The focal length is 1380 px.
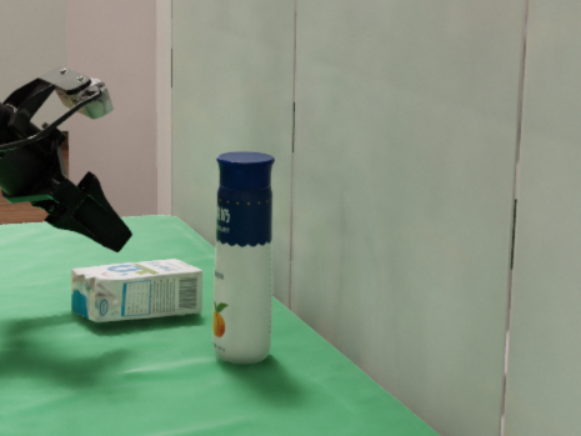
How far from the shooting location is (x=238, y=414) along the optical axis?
104.5 centimetres

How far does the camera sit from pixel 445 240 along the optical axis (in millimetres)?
994

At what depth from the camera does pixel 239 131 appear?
4.628 ft

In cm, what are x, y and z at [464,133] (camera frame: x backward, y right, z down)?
(-95.6, 12.0, -5.9)

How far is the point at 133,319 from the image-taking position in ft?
4.047

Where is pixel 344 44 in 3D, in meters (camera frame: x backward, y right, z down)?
(-1.140, 0.044, -0.144)

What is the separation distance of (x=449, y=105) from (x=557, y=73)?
14.4 cm

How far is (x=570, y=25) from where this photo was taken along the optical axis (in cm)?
82.2

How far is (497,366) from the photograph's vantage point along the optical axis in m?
0.935

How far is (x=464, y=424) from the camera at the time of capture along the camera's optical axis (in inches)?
38.85

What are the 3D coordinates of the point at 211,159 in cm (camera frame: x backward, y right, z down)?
(-150.5, -8.6, -6.4)

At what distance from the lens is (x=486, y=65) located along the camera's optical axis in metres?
0.920

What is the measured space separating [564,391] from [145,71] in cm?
131.8

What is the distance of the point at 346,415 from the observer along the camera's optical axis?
3.442ft
